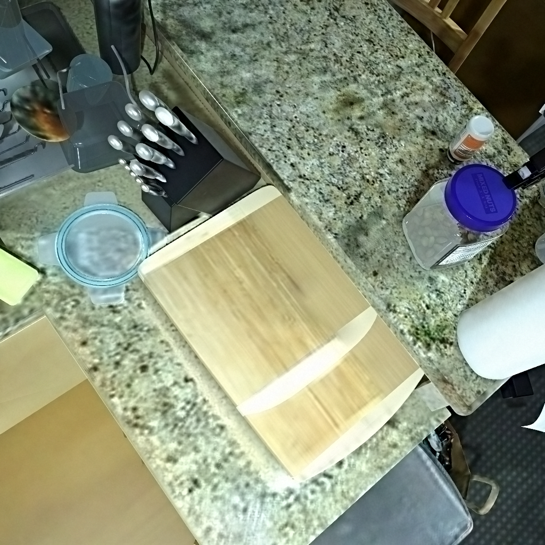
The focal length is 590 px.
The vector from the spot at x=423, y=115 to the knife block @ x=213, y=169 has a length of 49.9 cm.
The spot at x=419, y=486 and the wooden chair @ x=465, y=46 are 118.8 cm apart.
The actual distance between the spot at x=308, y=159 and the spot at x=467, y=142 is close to 30.0 cm.
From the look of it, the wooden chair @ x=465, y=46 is 164.9 cm from the camera.
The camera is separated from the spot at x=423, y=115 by 120.1 cm.
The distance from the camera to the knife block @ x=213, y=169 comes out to 95.5 cm.
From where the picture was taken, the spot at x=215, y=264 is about 108.2 cm away.
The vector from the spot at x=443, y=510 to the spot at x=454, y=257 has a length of 56.2 cm.
